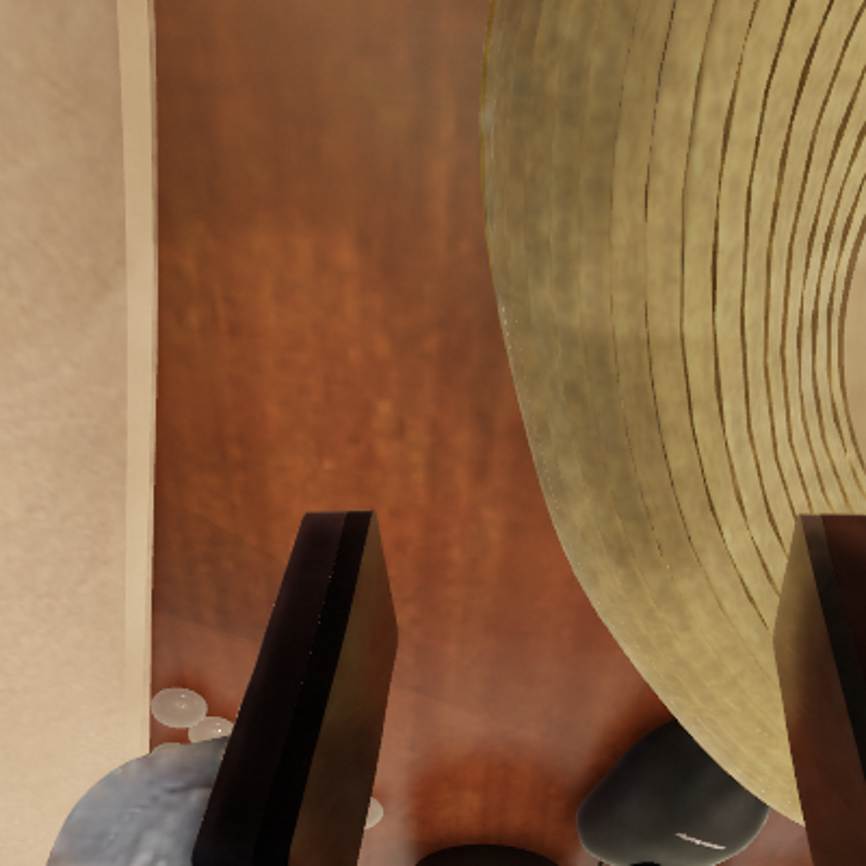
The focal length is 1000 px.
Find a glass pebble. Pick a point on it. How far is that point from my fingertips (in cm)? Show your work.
Where the fingertips would meet: at (584, 566), depth ≈ 10.9 cm
Glass pebble: at (180, 715), depth ≈ 36.7 cm
Ahead = object depth - fingertip depth = 36.7 - 10.9 = 25.8 cm
Right of the fingertips ≈ -14.7 cm
Down from the fingertips ≈ 8.9 cm
Distance = sqrt(ahead^2 + right^2 + down^2) = sqrt(25.8^2 + (-14.7)^2 + 8.9^2) = 31.0 cm
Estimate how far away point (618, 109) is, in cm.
11.9
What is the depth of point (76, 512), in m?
0.312
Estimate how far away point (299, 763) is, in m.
0.078
